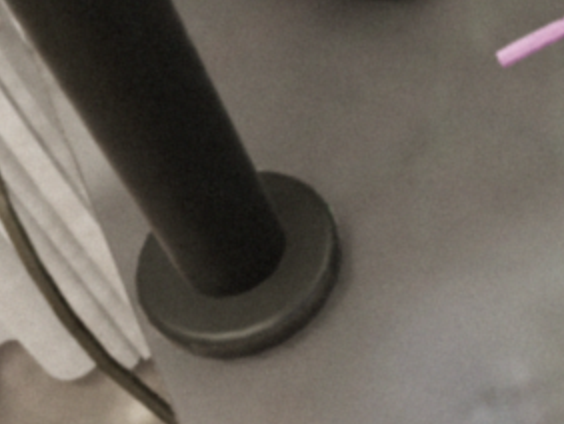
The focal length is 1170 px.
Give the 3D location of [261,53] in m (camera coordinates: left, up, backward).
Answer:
(0.006, 0.046, -0.338)

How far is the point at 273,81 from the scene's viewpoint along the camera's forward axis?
331 mm

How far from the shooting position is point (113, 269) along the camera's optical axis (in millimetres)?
1055

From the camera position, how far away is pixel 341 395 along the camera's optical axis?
27.0 cm

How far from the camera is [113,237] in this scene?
1.031ft

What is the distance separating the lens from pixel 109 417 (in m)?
1.220

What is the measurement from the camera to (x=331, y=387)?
0.272 metres

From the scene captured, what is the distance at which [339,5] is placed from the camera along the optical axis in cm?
34.1

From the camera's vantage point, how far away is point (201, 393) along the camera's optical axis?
0.281 meters

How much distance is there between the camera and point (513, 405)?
0.841ft
